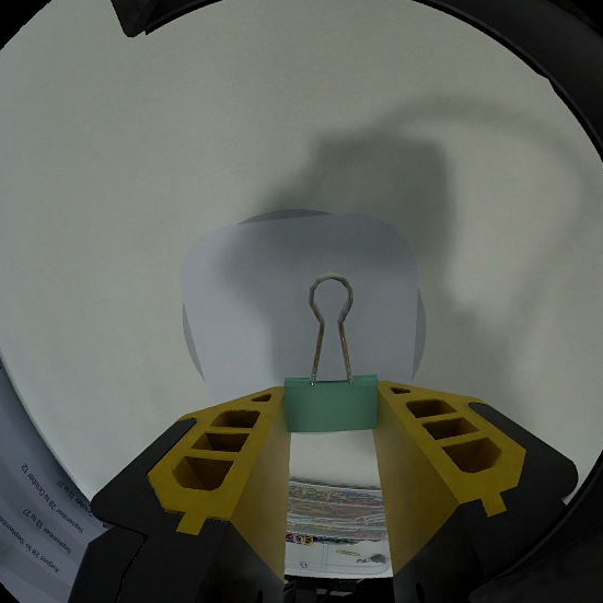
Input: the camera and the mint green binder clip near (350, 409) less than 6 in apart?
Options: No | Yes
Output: Yes
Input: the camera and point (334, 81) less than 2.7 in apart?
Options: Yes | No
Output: No
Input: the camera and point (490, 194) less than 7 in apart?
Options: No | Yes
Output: Yes
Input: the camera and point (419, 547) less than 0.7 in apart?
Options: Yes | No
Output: No
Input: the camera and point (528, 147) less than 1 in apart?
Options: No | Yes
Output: No
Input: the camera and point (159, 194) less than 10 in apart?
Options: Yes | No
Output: Yes
